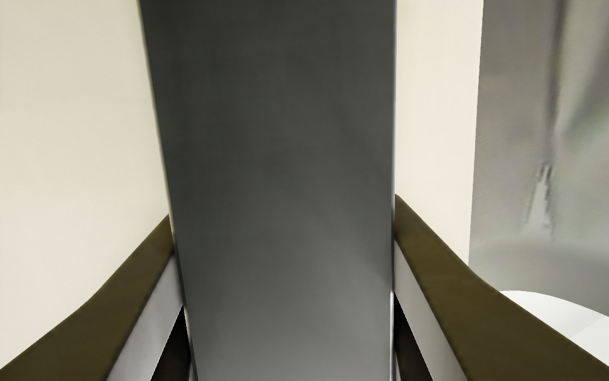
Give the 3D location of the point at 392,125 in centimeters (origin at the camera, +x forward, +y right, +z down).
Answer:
(8.8, 1.1, -0.8)

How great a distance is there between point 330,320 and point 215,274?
0.02 metres

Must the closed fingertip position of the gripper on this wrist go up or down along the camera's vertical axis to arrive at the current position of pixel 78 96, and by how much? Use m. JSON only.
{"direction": "up", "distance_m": 0.022}

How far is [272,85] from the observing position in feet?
0.28

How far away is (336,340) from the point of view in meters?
0.10

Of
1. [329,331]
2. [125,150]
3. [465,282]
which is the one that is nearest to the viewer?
[465,282]

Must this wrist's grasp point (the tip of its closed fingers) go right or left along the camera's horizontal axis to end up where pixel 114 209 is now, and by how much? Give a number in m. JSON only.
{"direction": "left", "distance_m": 0.032}

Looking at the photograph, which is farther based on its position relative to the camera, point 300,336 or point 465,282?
point 300,336

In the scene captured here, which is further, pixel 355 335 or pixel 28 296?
pixel 28 296

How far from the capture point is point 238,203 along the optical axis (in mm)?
92

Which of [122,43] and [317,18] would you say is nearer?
[317,18]

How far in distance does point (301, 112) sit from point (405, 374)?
0.140ft

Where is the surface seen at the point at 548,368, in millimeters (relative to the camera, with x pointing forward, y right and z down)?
(64, 22, 16)

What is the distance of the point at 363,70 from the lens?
8.5cm

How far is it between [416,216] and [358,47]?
3.0 centimetres

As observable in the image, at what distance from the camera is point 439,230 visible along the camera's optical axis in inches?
5.40

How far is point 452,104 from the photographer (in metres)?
0.12

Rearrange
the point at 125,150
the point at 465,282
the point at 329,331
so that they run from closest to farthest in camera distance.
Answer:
1. the point at 465,282
2. the point at 329,331
3. the point at 125,150

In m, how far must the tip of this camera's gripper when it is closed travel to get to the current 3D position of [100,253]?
0.04

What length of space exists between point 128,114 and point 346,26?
0.05 meters

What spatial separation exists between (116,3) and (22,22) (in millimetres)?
16

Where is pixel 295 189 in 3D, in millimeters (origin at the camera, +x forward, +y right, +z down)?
(91, -1, 0)

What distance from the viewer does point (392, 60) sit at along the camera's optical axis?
0.08m

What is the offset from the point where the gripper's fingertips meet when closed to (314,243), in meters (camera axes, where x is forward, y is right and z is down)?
(-0.024, 0.004, 0.001)

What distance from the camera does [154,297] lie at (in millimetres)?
86

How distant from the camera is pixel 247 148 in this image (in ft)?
0.29

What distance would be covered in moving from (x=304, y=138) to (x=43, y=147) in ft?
0.19
